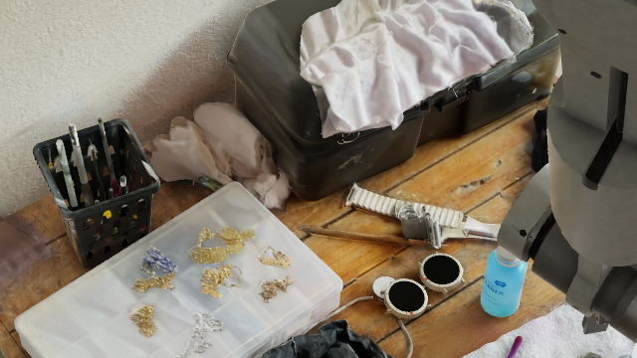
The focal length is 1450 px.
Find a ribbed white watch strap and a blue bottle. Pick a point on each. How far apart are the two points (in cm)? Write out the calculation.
Ribbed white watch strap: pixel (391, 205), depth ≈ 161.0 cm
Blue bottle: pixel (505, 283), depth ≈ 147.2 cm
Gap in the image plane ≈ 13.3 cm
Depth gap = 161.0 - 147.2 = 13.8 cm
Straight-line distance = √(gap in the image plane² + depth gap²) = √(13.3² + 13.8²) = 19.2 cm
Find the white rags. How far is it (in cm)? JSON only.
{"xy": [384, 74], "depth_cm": 150.9}
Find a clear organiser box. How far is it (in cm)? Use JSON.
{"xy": [248, 320], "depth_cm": 145.7}
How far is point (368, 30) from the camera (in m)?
1.504
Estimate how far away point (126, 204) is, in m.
1.486
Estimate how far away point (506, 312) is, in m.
1.513
